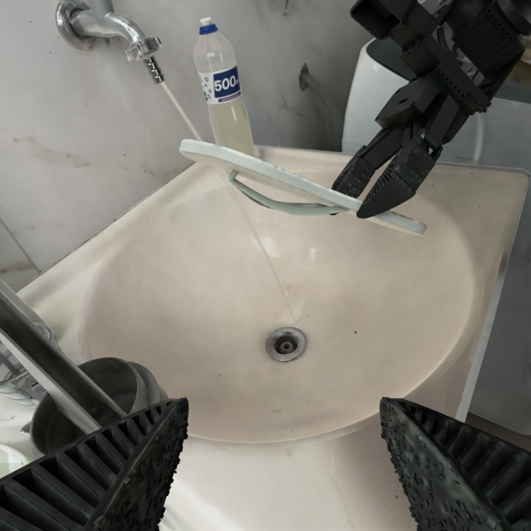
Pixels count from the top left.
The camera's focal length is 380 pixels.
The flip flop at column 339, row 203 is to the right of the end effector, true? yes
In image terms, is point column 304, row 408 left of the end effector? no
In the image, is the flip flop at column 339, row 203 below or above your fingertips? above
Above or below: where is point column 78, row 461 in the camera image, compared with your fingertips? below
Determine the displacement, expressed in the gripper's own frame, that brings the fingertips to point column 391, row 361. right 145 millimeters, then down 172 millimeters, then forward 305 millimeters
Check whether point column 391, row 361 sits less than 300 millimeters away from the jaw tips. no
